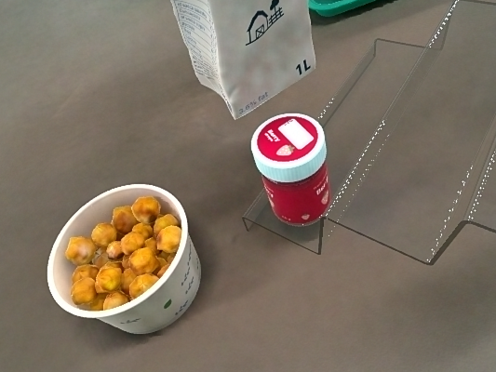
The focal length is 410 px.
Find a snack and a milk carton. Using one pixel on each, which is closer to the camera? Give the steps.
Snack: at (86, 290), depth ≈ 30.8 cm
Milk carton: at (241, 31), depth ≈ 24.9 cm
Compare the depths: 24.9 < 30.8
Answer: milk carton
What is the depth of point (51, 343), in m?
0.36
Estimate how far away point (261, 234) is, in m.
0.38
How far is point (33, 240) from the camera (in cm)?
43.8
